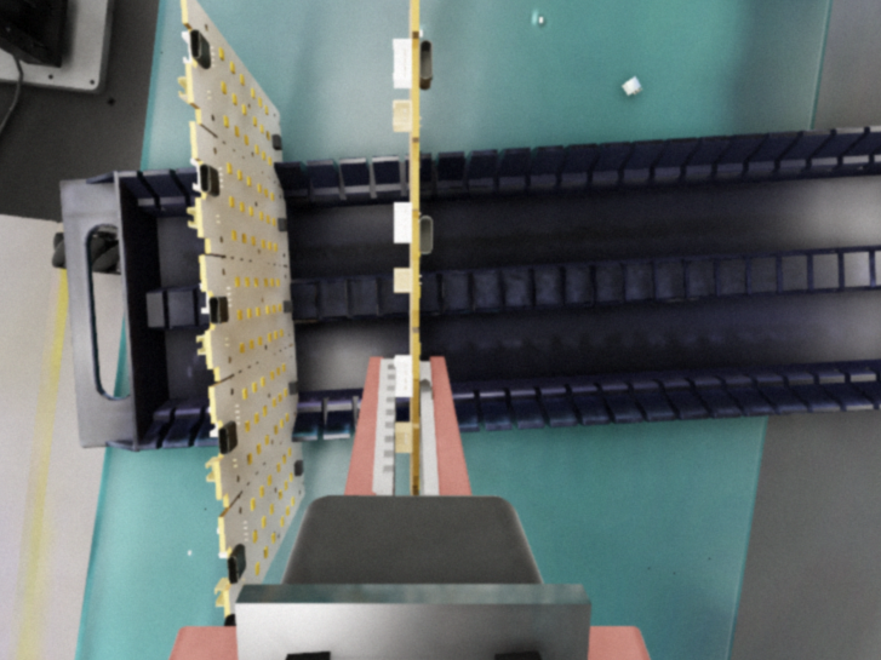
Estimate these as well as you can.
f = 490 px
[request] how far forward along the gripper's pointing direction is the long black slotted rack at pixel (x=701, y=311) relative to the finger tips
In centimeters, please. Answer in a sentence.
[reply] The gripper's remaining advance to be level with the long black slotted rack at pixel (x=701, y=311) is 12.0 centimeters.
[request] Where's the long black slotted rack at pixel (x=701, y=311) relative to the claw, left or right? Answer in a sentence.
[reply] Measured against the claw, the long black slotted rack at pixel (x=701, y=311) lies right.
